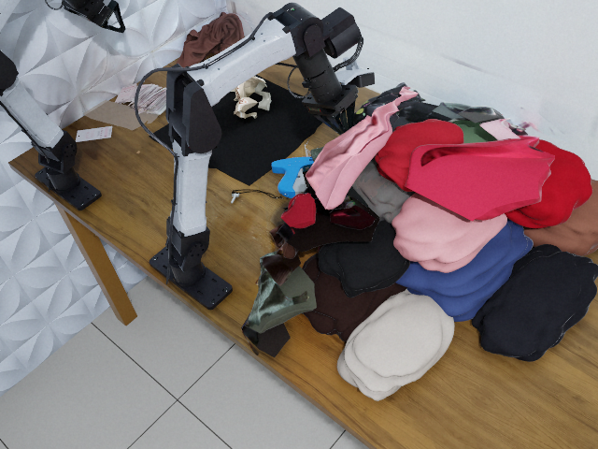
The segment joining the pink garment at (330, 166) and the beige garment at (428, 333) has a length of 0.36 meters.
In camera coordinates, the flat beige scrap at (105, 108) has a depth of 1.73 meters.
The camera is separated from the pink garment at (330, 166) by 1.16 meters.
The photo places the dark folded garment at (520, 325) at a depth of 1.10 meters.
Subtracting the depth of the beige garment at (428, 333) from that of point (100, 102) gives 0.65 meters.
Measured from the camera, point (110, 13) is 1.36 meters away.
